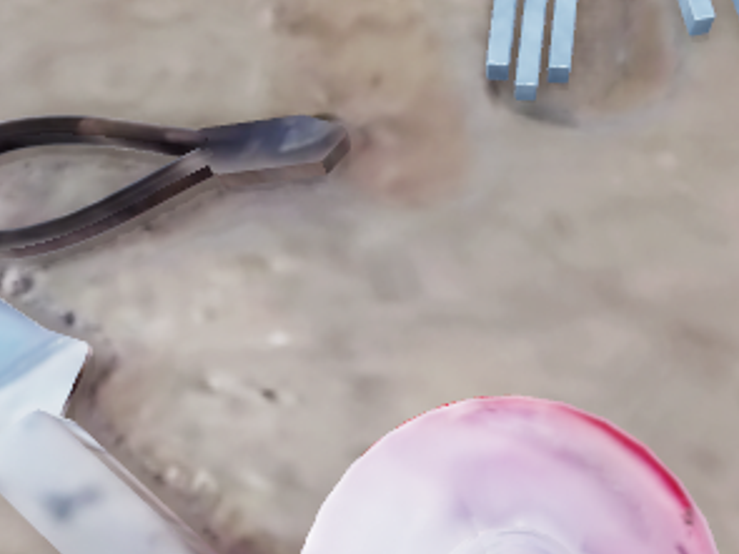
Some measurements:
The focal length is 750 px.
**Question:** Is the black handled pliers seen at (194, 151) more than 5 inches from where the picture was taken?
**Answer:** Yes

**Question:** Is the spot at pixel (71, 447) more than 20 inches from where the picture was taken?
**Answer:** No

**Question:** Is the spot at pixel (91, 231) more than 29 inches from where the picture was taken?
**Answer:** No

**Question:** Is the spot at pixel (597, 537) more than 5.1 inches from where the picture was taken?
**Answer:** No

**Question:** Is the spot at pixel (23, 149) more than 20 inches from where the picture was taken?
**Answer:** No

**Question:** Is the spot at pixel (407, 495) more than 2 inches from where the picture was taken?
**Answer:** Yes

